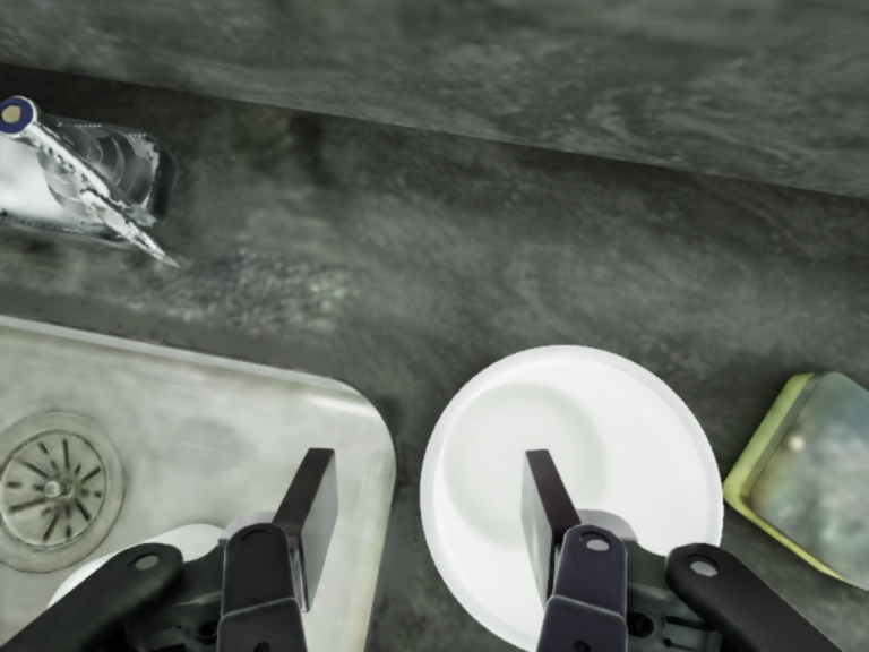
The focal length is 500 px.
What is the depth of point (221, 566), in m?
0.098
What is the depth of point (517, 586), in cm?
15.6
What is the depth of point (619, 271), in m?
0.230
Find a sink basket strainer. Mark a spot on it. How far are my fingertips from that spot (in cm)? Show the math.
Where the fingertips would meet: at (431, 475), depth ≈ 14.6 cm
Sink basket strainer: at (63, 497), depth ≈ 38.1 cm
Ahead = object depth − fingertip depth = 38.1 − 14.6 = 23.5 cm
Right of the fingertips ≈ -28.4 cm
Down from the fingertips ≈ 8.8 cm
Distance = √(ahead² + right² + down²) = √(23.5² + (-28.4)² + 8.8²) = 37.9 cm
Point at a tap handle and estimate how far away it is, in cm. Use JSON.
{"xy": [132, 226], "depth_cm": 12.2}
